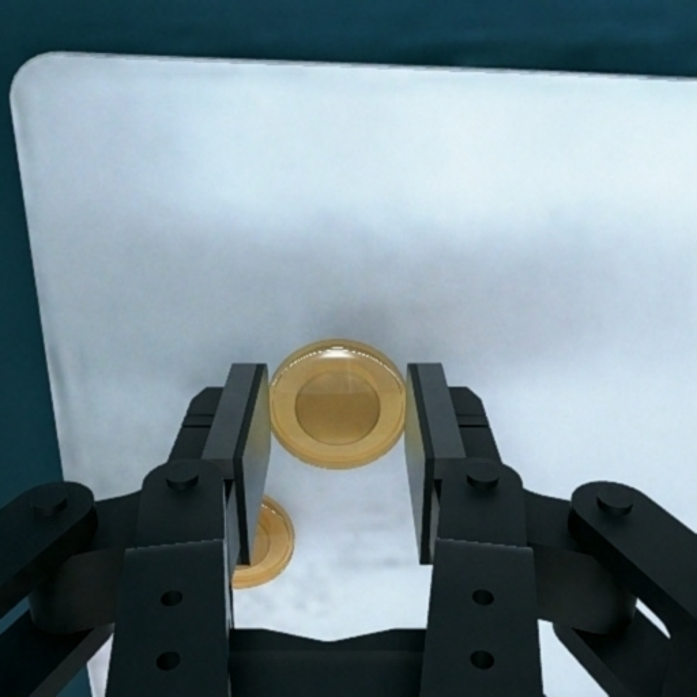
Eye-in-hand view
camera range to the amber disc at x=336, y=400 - 15.9 cm
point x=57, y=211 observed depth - 16.0 cm
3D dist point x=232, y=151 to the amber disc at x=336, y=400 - 5.4 cm
